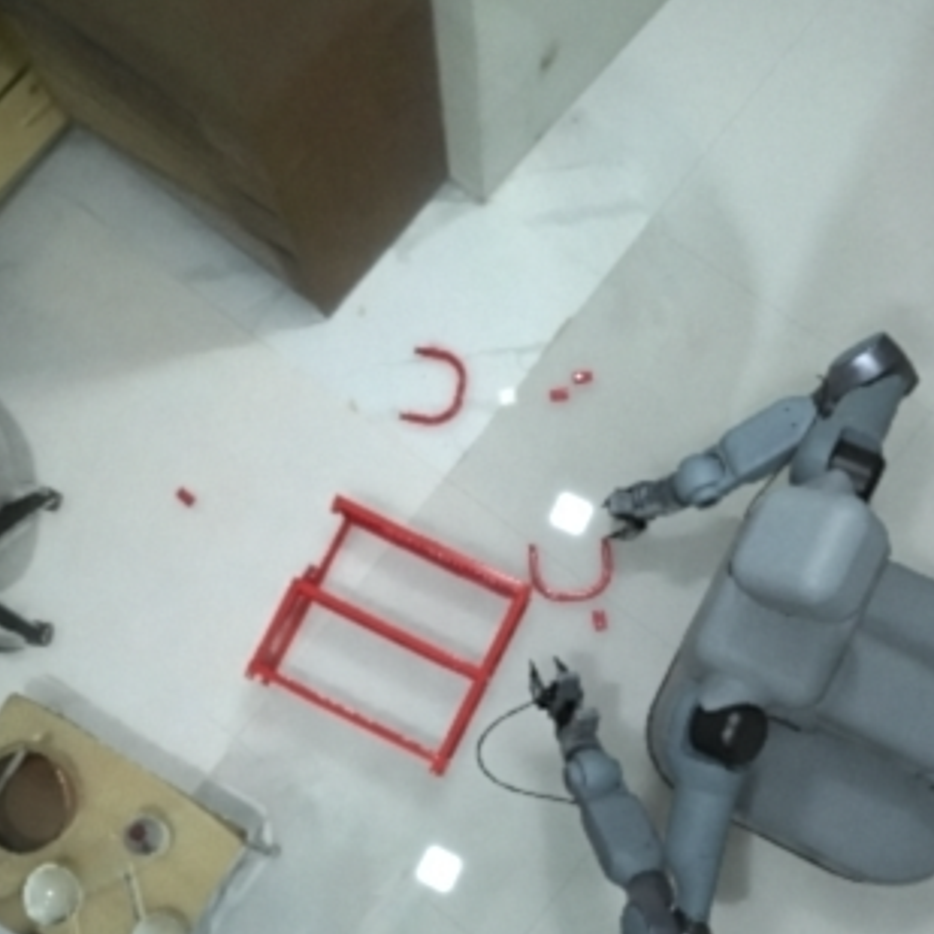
Depth reading at the red plastic rack? Give it in centimetres. Spell it out. Two hundred twenty-two centimetres.
Could you tell me whether the red plastic rack would fit into a gap 100 centimetres wide? Yes or no? Yes.
What's the distance between the red plastic rack at x=479, y=684 and the brown cooking pot at x=43, y=808? Give it in centimetres. Spell it out. Eighty-nine centimetres.
